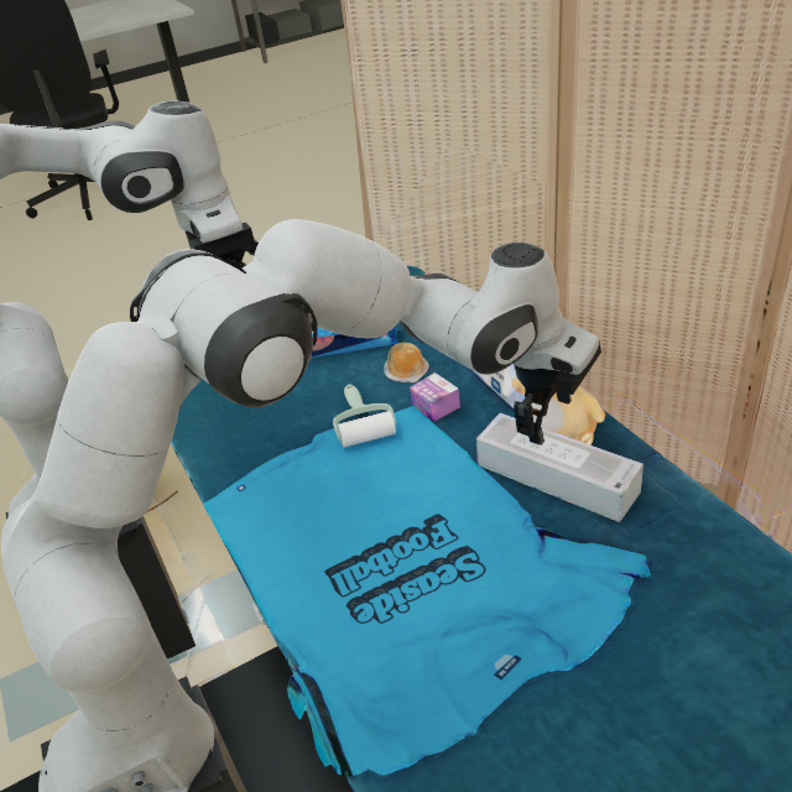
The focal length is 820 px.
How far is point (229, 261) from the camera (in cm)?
130.0
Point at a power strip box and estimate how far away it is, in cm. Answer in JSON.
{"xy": [574, 470], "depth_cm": 131.0}
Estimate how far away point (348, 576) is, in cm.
127.0
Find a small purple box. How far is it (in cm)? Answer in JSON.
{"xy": [431, 391], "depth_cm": 154.0}
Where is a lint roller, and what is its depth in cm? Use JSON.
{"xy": [364, 430], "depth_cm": 148.7}
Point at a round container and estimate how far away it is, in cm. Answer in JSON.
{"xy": [400, 354], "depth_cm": 164.7}
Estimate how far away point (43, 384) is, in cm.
115.4
